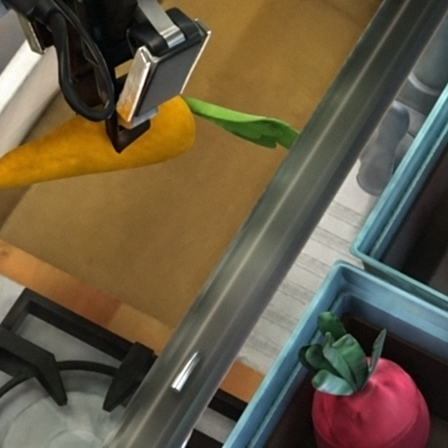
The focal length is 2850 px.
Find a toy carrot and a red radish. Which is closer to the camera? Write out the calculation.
Toy carrot: pixel (172, 123), depth ≈ 136.0 cm
Red radish: pixel (379, 417), depth ≈ 121.2 cm
Comparison: 121.2 < 136.0
Answer: red radish
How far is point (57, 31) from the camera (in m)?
1.157
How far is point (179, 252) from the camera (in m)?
1.555
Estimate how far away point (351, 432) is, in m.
1.214
